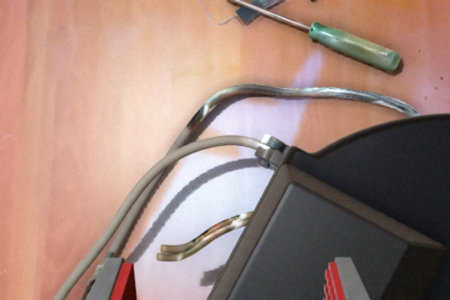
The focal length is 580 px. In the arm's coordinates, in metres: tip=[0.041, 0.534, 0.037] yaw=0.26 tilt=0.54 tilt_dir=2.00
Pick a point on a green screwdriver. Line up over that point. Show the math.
Green screwdriver: at (381, 60)
Where the gripper would land: (259, 266)
Offset right in the picture ≈ 0.084 m
Offset up in the picture ≈ 0.148 m
Picture right, in the arm's axes = (cos(yaw), sin(yaw)) = (cos(0.26), sin(0.26)) = (0.966, 0.257)
Picture up, in the arm's axes = (-sin(yaw), cos(yaw)) = (-0.257, 0.966)
Move = offset right × picture right + offset up × picture up = 0.084 × (0.966, 0.257) + 0.148 × (-0.257, 0.966) = (0.043, 0.165) m
New position = tip + move = (0.041, 0.534) + (0.043, 0.165) = (0.084, 0.699) m
Length of the move = √(0.043² + 0.165²) = 0.171 m
Lined up before moving (within 0.02 m)? 0.171 ≥ 0.02, so no
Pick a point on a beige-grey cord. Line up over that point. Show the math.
Beige-grey cord: at (174, 156)
Where the gripper would land: (259, 266)
Offset right in the picture ≈ -0.066 m
Offset up in the picture ≈ 0.071 m
Picture right, in the arm's axes = (cos(yaw), sin(yaw)) = (cos(0.26), sin(0.26)) = (0.966, 0.257)
Picture up, in the arm's axes = (-sin(yaw), cos(yaw)) = (-0.257, 0.966)
Move = offset right × picture right + offset up × picture up = -0.066 × (0.966, 0.257) + 0.071 × (-0.257, 0.966) = (-0.082, 0.052) m
New position = tip + move = (0.041, 0.534) + (-0.082, 0.052) = (-0.041, 0.586) m
Length of the move = √((-0.082)² + 0.052²) = 0.097 m
Lined up before moving (within 0.02 m)? 0.097 ≥ 0.02, so no
